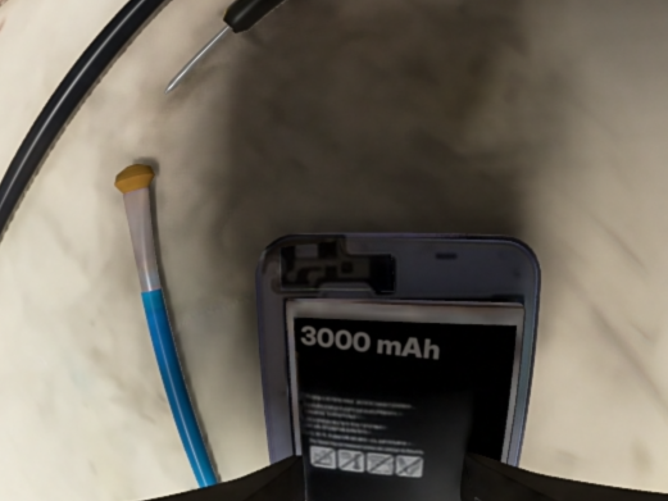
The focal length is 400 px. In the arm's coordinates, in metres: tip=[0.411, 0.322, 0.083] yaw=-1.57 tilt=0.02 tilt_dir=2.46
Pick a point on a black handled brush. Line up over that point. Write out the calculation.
Black handled brush: at (36, 139)
Spot straight below the gripper: (383, 465)
Gap right in the image ~ -0.118 m
Gap up in the image ~ 0.102 m
Image right, in the arm's axes = (cos(yaw), sin(yaw)) = (cos(-1.57), sin(-1.57)) = (0.001, -1.000)
Image up, in the arm's axes = (-sin(yaw), cos(yaw)) = (1.000, 0.001)
Move = gap right * image right + gap up * image up = -0.118 * (0.001, -1.000) + 0.102 * (1.000, 0.001) = (0.102, 0.118) m
New position = tip + move = (0.411, 0.322) + (0.102, 0.118) = (0.513, 0.440) m
Length of the move = sqrt(0.102**2 + 0.118**2) = 0.156 m
Already lined up (within 0.02 m)? 0.156 >= 0.02, so no
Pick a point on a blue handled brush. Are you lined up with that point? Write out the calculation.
Blue handled brush: at (157, 315)
Spot straight below the gripper: (383, 465)
Gap right in the image ~ -0.068 m
Gap up in the image ~ 0.042 m
Image right, in the arm's axes = (cos(yaw), sin(yaw)) = (cos(-1.57), sin(-1.57)) = (0.001, -1.000)
Image up, in the arm's axes = (-sin(yaw), cos(yaw)) = (1.000, 0.001)
Move = gap right * image right + gap up * image up = -0.068 * (0.001, -1.000) + 0.042 * (1.000, 0.001) = (0.042, 0.068) m
New position = tip + move = (0.411, 0.322) + (0.042, 0.068) = (0.453, 0.390) m
Length of the move = sqrt(0.042**2 + 0.068**2) = 0.080 m
Lined up (within 0.02 m)? 0.080 >= 0.02, so no
